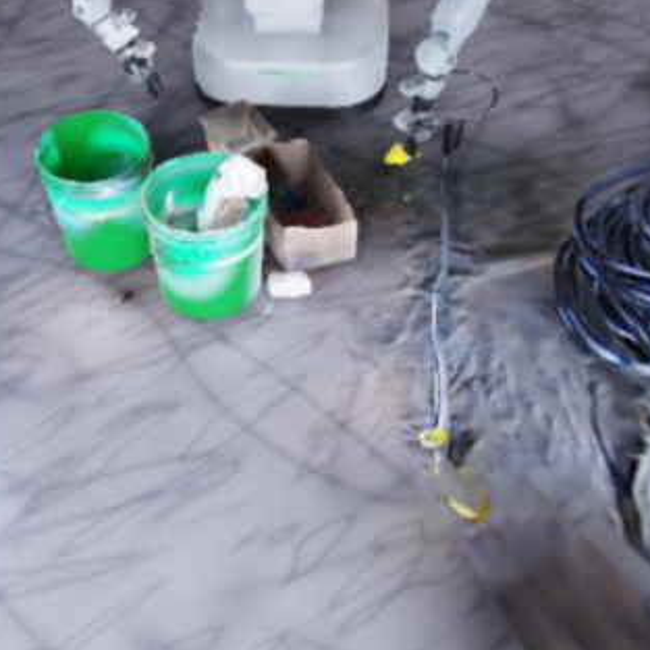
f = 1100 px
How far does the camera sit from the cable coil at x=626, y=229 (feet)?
around 9.3 ft
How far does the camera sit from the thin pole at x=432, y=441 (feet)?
around 8.4 ft
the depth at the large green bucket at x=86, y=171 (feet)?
around 9.7 ft
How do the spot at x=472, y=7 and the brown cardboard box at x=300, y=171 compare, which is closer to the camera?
the spot at x=472, y=7
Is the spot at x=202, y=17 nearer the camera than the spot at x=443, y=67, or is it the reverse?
the spot at x=443, y=67
